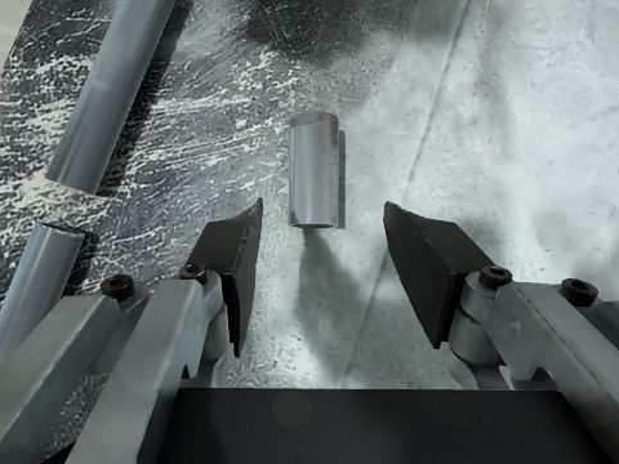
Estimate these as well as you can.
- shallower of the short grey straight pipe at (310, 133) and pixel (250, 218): Pixel (250, 218).
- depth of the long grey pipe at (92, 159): 16 centimeters.
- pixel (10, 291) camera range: 16 centimeters.
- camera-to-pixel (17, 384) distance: 4 centimeters.
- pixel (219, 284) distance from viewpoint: 7 centimeters.
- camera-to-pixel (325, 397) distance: 4 centimeters.
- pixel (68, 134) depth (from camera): 16 centimeters.
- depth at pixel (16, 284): 16 centimeters.
